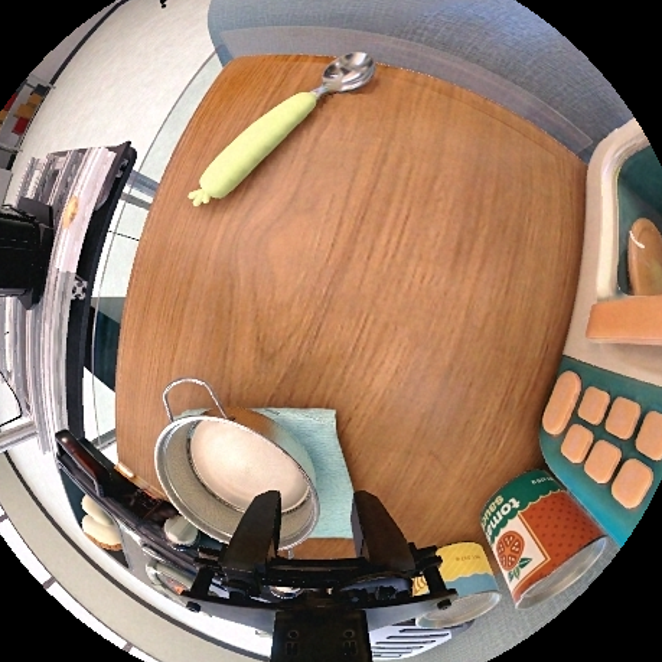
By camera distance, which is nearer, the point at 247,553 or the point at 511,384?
the point at 247,553

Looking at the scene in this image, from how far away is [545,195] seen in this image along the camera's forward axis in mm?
114

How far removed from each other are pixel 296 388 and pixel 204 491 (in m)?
0.11

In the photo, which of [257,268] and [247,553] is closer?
[247,553]

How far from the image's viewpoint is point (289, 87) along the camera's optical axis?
4.79 inches

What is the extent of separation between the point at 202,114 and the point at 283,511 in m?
0.29

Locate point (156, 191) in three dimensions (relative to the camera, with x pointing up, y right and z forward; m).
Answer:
(0.100, -0.124, 0.139)

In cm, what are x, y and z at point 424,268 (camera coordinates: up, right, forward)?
(3.2, 5.0, 12.9)

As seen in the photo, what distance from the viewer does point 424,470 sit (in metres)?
0.14

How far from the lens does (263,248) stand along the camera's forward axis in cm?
13.6

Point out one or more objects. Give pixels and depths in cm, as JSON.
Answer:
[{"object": "spoon", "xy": [237, 163], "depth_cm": 11.6}, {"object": "tomato sauce can", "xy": [511, 517], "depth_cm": 11.0}, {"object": "silver container", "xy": [217, 488], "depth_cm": 14.7}]

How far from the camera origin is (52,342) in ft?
0.53

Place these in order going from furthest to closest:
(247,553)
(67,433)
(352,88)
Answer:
(67,433) → (352,88) → (247,553)

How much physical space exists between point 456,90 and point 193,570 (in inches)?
15.86

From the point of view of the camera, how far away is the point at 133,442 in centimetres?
16.3

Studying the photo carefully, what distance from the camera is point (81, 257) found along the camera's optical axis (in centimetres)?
19.2

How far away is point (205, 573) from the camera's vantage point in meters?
0.06

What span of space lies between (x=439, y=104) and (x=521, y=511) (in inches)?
10.39
